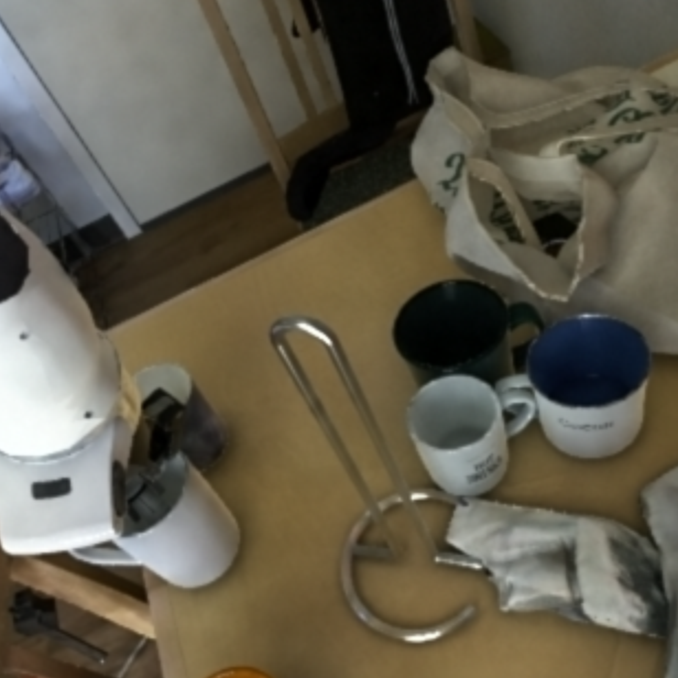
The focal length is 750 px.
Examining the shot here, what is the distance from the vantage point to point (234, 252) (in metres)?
2.247

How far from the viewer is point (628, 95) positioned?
0.768m

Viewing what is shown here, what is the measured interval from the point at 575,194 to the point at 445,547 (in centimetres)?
35.8

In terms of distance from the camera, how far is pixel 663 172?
0.654m

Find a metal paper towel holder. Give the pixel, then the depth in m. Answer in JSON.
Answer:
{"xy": [287, 320], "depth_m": 0.404}

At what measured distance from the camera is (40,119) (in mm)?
2137

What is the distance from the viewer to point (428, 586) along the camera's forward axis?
1.990 feet

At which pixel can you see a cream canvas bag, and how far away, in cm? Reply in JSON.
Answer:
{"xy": [500, 144], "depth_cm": 84.6}

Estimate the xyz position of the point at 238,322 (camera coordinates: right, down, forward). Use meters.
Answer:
(-0.114, -0.014, 0.883)

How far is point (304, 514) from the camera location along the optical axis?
2.258 feet

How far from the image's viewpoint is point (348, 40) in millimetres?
1440

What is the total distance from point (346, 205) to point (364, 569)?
0.933m

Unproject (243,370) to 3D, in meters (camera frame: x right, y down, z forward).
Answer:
(-0.104, 0.040, 0.830)

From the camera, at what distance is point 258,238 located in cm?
225.3

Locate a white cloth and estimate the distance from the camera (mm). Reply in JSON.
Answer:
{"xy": [604, 588], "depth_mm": 523}
